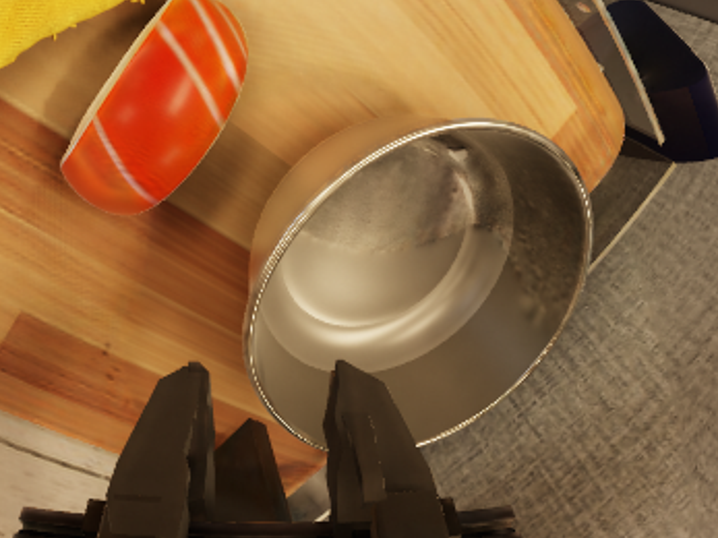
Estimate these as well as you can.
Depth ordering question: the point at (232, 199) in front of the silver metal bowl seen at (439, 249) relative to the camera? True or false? True.
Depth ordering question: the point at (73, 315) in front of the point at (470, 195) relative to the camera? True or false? True.
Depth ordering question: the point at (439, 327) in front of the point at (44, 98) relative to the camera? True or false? False.
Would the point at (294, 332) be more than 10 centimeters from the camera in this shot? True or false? True.
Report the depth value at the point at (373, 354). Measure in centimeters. 21.4 centimeters.
